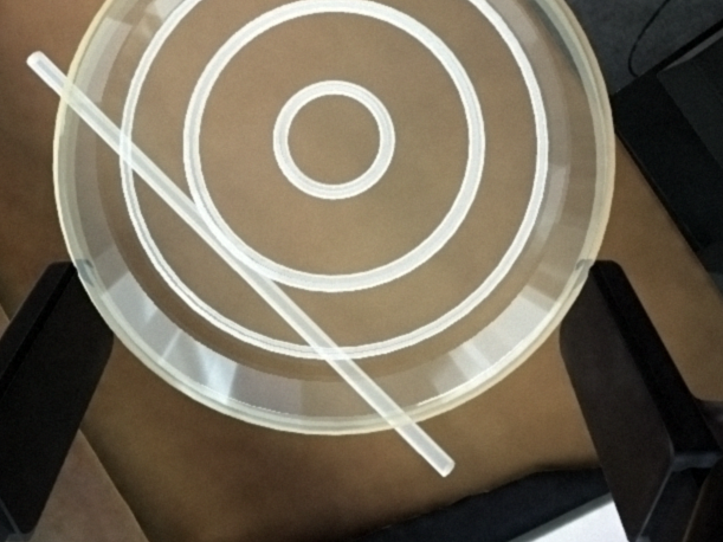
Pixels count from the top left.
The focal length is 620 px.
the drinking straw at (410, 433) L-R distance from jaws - 2.1 cm right.
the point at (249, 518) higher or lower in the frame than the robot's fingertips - Lower.
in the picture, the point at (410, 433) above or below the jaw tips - Below.
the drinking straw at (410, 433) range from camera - 20.0 cm.
